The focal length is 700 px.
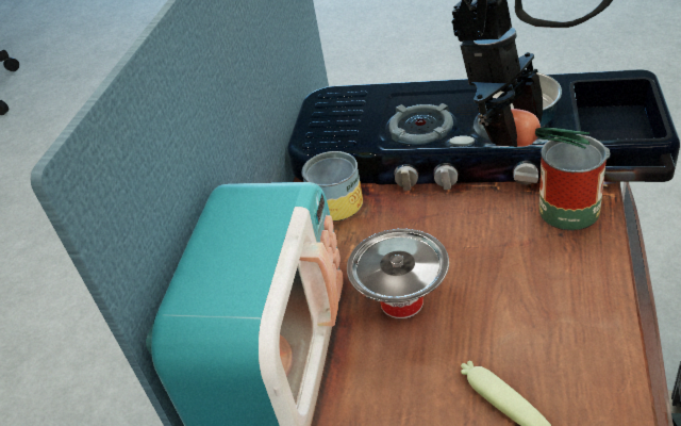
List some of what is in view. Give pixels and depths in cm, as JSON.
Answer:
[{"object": "stove knob", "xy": [522, 171], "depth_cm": 82.0}, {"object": "silver lid", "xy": [400, 275], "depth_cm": 66.8}]

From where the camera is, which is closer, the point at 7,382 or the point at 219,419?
the point at 219,419

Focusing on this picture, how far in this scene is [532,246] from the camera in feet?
2.49

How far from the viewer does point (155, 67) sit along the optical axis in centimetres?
58.1

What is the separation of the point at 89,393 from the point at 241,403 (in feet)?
3.80

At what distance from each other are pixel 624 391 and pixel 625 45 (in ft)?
6.62

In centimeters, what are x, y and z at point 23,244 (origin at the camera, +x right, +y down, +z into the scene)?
(-91.4, 9.1, 203.2)

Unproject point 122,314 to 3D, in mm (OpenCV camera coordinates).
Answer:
(-165, 77, 532)

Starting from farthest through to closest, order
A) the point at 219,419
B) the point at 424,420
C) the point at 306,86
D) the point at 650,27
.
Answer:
the point at 650,27
the point at 306,86
the point at 424,420
the point at 219,419

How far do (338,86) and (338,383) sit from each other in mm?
473

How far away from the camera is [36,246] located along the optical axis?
6.612ft

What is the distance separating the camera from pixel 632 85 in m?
0.90

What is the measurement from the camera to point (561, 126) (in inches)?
33.21

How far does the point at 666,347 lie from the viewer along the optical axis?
1.45 meters

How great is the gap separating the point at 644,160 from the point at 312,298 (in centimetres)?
42.0

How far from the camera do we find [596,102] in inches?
36.31

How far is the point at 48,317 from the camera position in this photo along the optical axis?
5.860ft

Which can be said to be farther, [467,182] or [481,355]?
[467,182]
